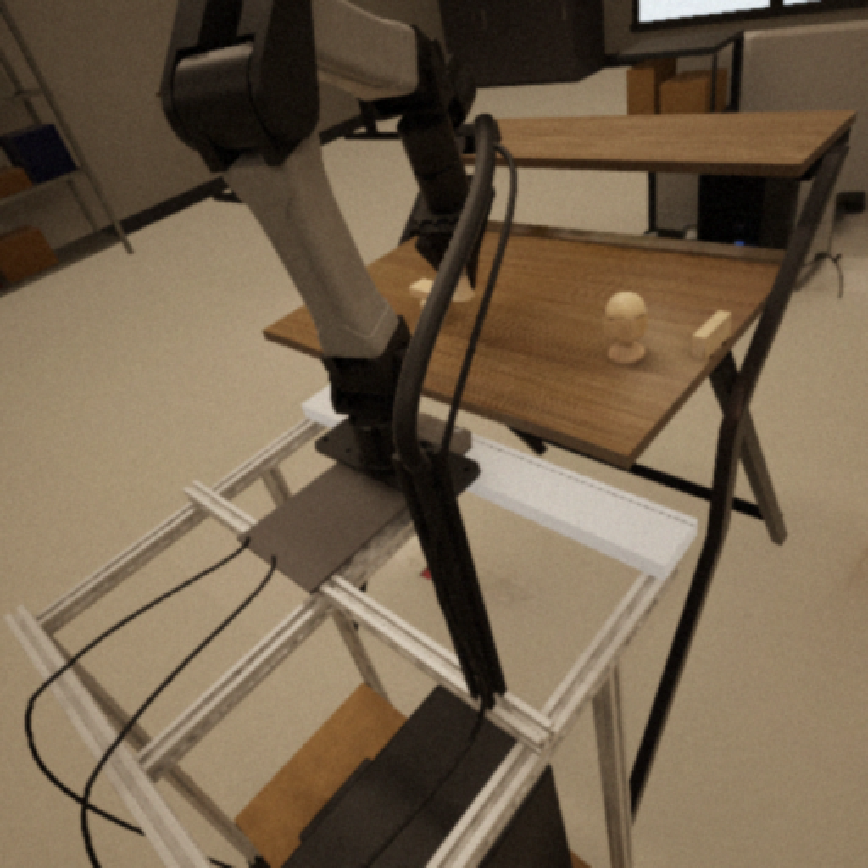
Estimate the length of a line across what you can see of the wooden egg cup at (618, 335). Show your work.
Physical size ≈ 3.8 cm
Opposite edges: (606, 335), (642, 335)
Apparent size = 642 − 606 = 36 px
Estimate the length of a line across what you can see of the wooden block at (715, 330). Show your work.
Physical size ≈ 6.7 cm
Opposite edges: (691, 354), (732, 314)
Apparent size = √((732 − 691)² + (354 − 314)²) = 57 px
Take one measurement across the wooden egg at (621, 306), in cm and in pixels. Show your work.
Physical size ≈ 3.8 cm
Opposite edges: (606, 306), (643, 306)
Apparent size = 643 − 606 = 37 px
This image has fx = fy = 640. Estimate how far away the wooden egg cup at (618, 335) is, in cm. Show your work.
Distance = focal length × physical size / apparent size = 640 × 3.8 / 36 = 67.6 cm
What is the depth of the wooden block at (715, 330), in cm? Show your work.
Distance = focal length × physical size / apparent size = 640 × 6.7 / 57 = 75.2 cm
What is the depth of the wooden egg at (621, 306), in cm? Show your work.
Distance = focal length × physical size / apparent size = 640 × 3.8 / 37 = 65.7 cm
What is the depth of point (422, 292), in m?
0.895
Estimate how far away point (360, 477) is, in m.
0.686
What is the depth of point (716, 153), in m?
0.820
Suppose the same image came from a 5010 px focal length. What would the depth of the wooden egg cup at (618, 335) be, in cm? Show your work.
Distance = focal length × physical size / apparent size = 5010 × 3.8 / 36 = 528.8 cm
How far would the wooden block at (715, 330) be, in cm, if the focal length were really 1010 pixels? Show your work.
Distance = focal length × physical size / apparent size = 1010 × 6.7 / 57 = 118.7 cm
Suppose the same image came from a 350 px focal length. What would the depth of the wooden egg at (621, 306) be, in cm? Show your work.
Distance = focal length × physical size / apparent size = 350 × 3.8 / 37 = 35.9 cm
